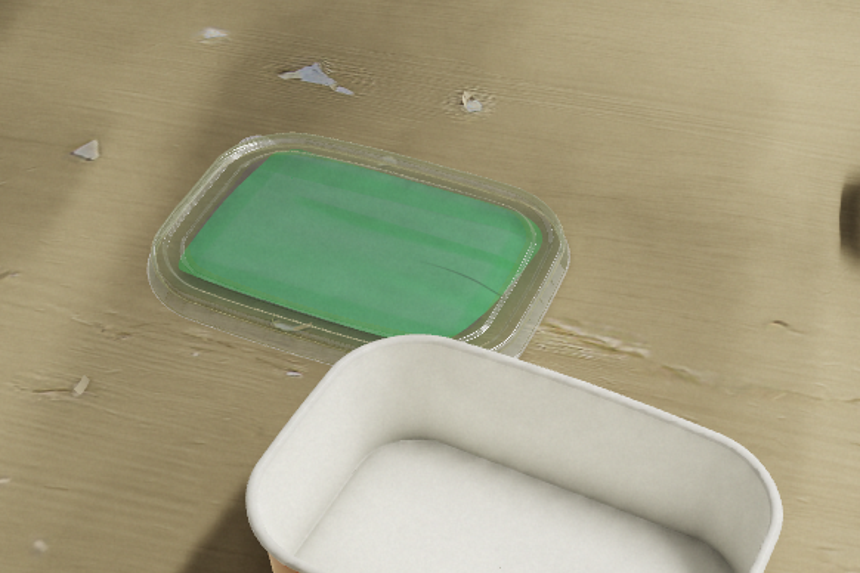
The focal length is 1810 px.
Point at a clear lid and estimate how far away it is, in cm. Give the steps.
Location: (256, 220)
Edge pixels: (174, 208), (547, 308)
Size in the image = sqrt((547 - 174)^2 + (308 - 208)^2) = 386 px
True size ≈ 16.7 cm
Distance = focal length * true size / size in the image = 1810 * 16.7 / 386 = 78.3 cm
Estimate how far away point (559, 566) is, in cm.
63.2
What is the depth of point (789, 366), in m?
0.718
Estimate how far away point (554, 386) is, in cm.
63.9
